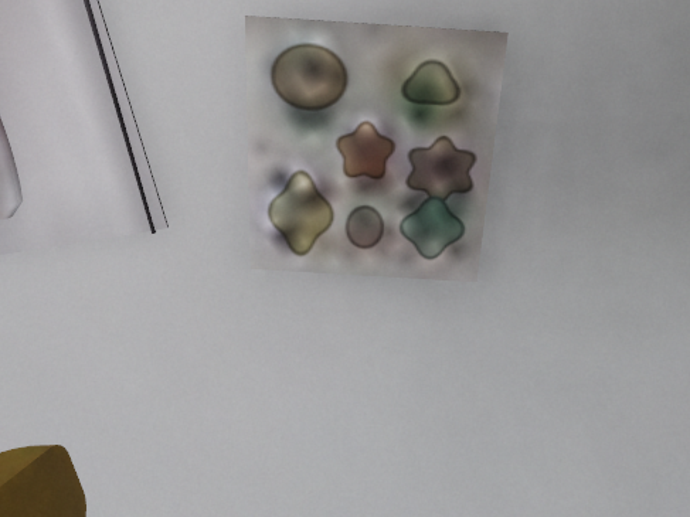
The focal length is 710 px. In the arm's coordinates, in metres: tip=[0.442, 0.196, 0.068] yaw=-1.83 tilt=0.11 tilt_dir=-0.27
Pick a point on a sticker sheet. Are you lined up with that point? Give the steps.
Sticker sheet: pixel (373, 148)
Where the gripper would land: (403, 176)
Offset right in the picture ≈ -0.009 m
Offset up in the picture ≈ 0.009 m
Picture right, in the arm's axes = (cos(yaw), sin(yaw)) = (cos(-1.83), sin(-1.83)) = (-0.256, -0.967)
Picture up, in the arm's axes = (-sin(yaw), cos(yaw)) = (0.967, -0.256)
Move = offset right * picture right + offset up * picture up = -0.009 * (-0.256, -0.967) + 0.009 * (0.967, -0.256) = (0.011, 0.006) m
Goal = tip + move = (0.442, 0.196) + (0.011, 0.006) = (0.453, 0.202) m
Length of the move = sqrt(0.011^2 + 0.006^2) = 0.013 m
Lined up (within 0.02 m)? 0.013 < 0.02, so yes
